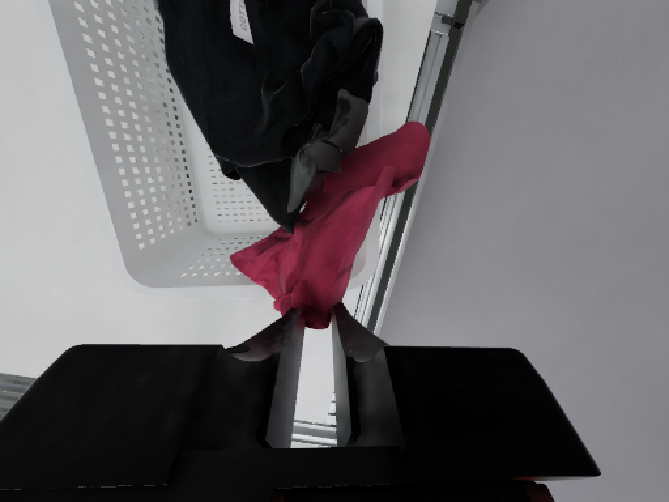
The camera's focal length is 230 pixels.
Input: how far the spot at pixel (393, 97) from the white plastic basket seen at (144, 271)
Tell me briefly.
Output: That's roughly 13.7 inches.
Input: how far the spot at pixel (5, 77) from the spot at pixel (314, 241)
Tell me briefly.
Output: That's roughly 17.7 inches.
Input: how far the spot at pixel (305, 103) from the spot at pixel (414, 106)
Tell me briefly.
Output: That's roughly 8.0 inches.
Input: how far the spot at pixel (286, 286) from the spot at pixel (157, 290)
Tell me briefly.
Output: That's roughly 6.5 inches.
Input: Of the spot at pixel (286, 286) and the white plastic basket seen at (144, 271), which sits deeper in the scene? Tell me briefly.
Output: The white plastic basket seen at (144, 271), it's more distant.
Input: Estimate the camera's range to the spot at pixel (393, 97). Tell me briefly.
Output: 11.2 inches.
